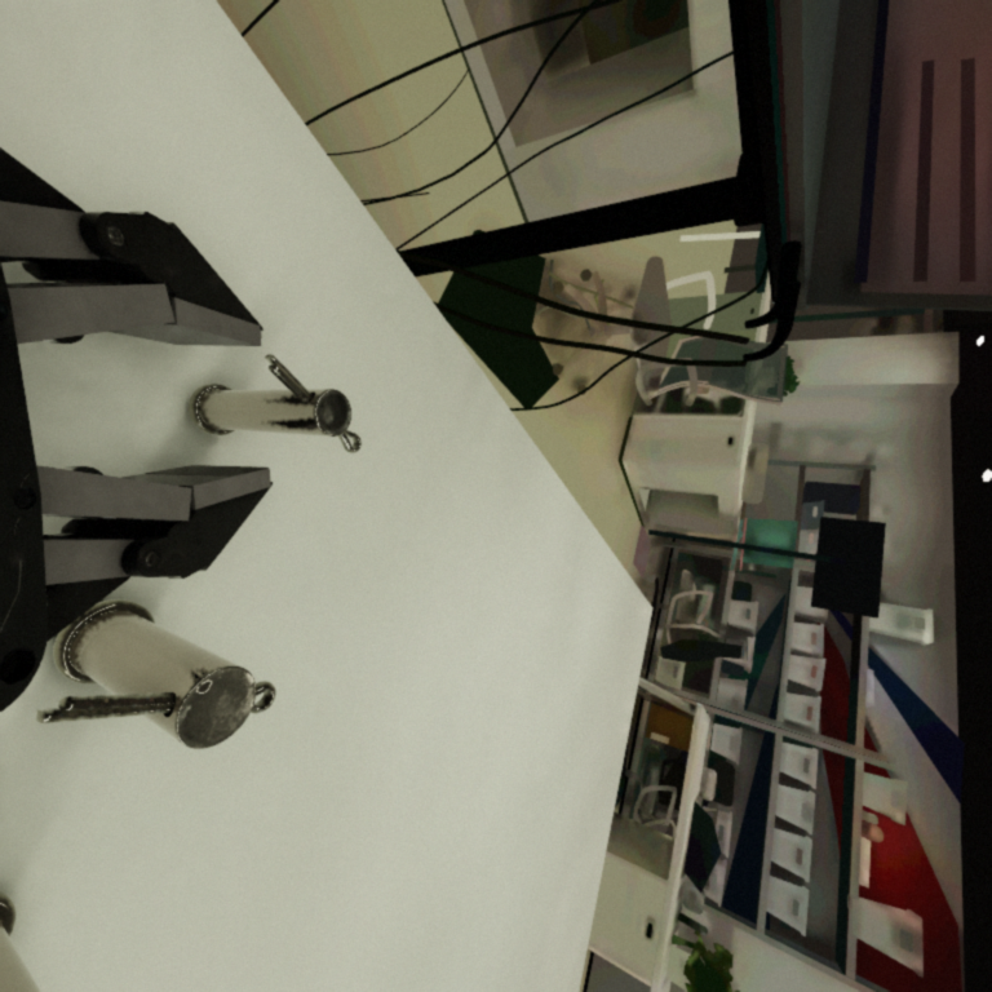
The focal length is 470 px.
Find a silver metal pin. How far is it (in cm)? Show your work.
Position in the image: (216, 401)
Endpoints: (269, 432), (270, 390)
Size in pixels = √((270 − 269)² + (432 − 390)²) = 42 px
Real size ≈ 1.3 cm
Depth = focal length × real size ÷ size in pixels = 470 × 1.3 ÷ 42 = 14.5 cm
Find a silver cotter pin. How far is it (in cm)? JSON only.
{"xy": [89, 708], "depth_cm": 9.6}
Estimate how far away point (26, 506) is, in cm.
6.4
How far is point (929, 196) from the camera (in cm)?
26.5
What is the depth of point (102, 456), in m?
0.14
